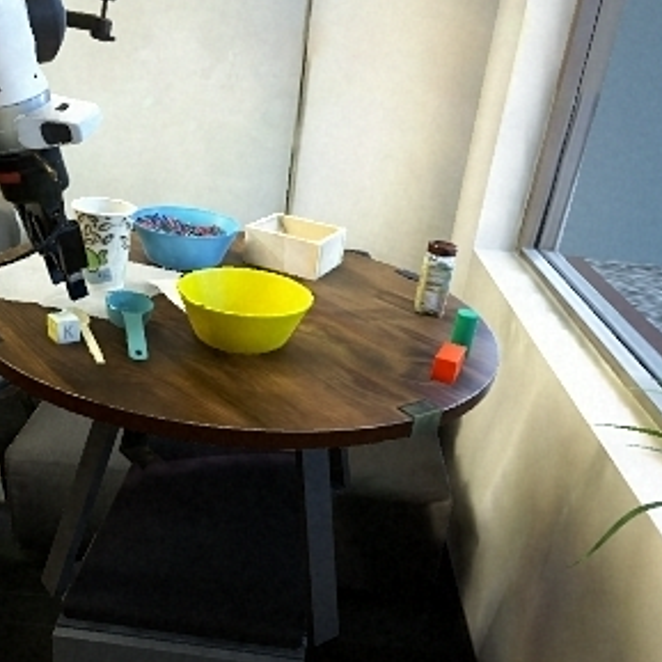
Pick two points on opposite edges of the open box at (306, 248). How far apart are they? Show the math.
Actual size ≈ 17.2 cm
Opposite edges: (245, 234), (341, 257)
Size in the image = √((341 − 245)² + (257 − 234)²) = 99 px
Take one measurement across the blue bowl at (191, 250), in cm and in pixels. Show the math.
Actual size ≈ 14.5 cm
Opposite edges: (140, 238), (233, 238)
Size in the image = 233 − 140 = 93 px
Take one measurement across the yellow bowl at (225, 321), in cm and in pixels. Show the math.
Actual size ≈ 14.4 cm
Opposite edges: (187, 311), (304, 311)
Size in the image = 304 − 187 = 117 px
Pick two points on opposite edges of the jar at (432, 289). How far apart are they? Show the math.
Actual size ≈ 9.1 cm
Opposite edges: (427, 315), (440, 256)
Size in the image = √((440 − 427)² + (315 − 256)²) = 60 px
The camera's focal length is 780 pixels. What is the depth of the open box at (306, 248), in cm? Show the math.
Distance from the camera = focal length × actual size ÷ size in the image = 780 × 17.2 ÷ 99 = 135.5 cm
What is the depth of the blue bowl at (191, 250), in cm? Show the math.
Distance from the camera = focal length × actual size ÷ size in the image = 780 × 14.5 ÷ 93 = 121.6 cm
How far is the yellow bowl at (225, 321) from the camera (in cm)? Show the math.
Distance from the camera = focal length × actual size ÷ size in the image = 780 × 14.4 ÷ 117 = 96.0 cm
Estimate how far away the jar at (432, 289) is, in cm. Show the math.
Distance from the camera = focal length × actual size ÷ size in the image = 780 × 9.1 ÷ 60 = 118.3 cm
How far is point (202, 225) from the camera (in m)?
1.336
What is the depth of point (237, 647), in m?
1.155
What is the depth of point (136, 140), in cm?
263.6
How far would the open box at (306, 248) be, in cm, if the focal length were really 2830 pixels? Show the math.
Distance from the camera = focal length × actual size ÷ size in the image = 2830 × 17.2 ÷ 99 = 491.7 cm
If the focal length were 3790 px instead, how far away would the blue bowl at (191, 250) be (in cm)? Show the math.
Distance from the camera = focal length × actual size ÷ size in the image = 3790 × 14.5 ÷ 93 = 590.9 cm
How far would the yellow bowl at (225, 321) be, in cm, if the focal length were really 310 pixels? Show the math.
Distance from the camera = focal length × actual size ÷ size in the image = 310 × 14.4 ÷ 117 = 38.2 cm
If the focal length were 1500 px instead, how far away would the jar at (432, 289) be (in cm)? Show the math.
Distance from the camera = focal length × actual size ÷ size in the image = 1500 × 9.1 ÷ 60 = 227.5 cm
